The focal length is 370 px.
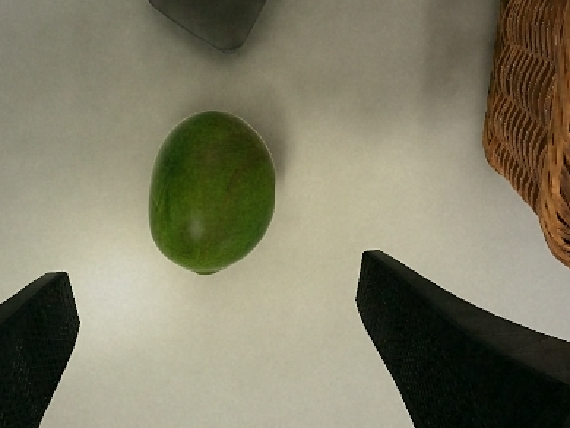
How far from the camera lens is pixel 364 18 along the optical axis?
0.213 metres

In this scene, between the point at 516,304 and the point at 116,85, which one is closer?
the point at 116,85

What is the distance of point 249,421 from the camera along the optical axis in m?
0.268

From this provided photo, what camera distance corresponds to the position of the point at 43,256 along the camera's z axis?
21.4 centimetres

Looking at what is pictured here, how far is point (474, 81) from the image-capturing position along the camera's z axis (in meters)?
0.234

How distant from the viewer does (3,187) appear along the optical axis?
0.201 m

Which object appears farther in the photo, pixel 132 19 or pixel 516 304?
pixel 516 304

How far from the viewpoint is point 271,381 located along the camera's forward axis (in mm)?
263

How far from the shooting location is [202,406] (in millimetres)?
258

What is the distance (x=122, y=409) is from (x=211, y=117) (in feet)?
0.697

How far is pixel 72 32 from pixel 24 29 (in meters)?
0.024

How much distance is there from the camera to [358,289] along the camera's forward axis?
0.128 m

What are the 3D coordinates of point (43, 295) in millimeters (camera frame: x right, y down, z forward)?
(-62, 21, 91)

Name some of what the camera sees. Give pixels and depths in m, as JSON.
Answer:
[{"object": "green fruit", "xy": [193, 225], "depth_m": 0.161}]

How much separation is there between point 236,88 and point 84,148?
9.4 centimetres

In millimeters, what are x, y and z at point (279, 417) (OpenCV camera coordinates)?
(-4, 150, 272)

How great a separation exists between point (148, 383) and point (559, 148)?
26.5 centimetres

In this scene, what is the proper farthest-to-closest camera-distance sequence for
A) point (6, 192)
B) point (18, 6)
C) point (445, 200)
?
point (445, 200), point (6, 192), point (18, 6)
